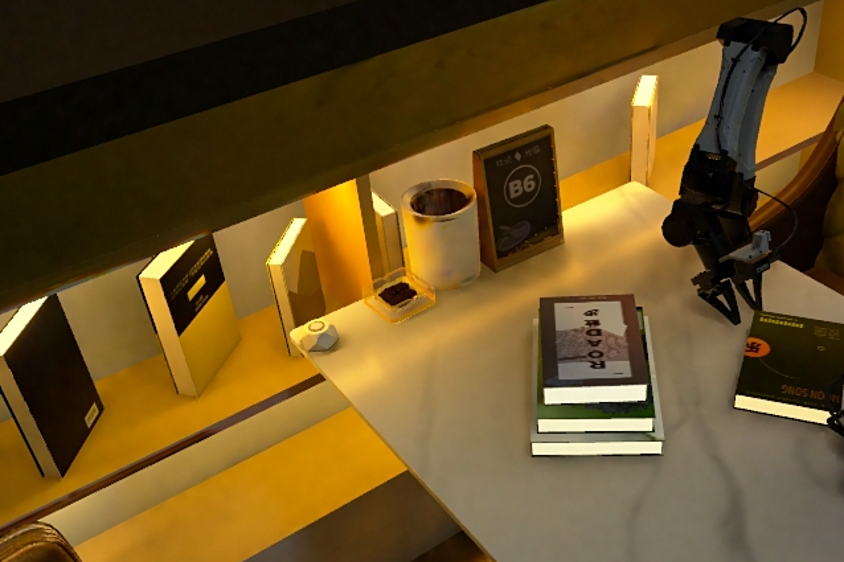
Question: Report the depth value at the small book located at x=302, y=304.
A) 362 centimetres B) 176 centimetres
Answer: B)

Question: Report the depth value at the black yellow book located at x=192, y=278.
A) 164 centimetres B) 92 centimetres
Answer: A)

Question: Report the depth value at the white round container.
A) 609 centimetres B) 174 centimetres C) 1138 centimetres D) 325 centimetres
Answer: B)

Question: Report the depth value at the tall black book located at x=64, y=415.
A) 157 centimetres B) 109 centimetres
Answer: A)

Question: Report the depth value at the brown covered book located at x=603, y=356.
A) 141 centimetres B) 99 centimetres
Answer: A)

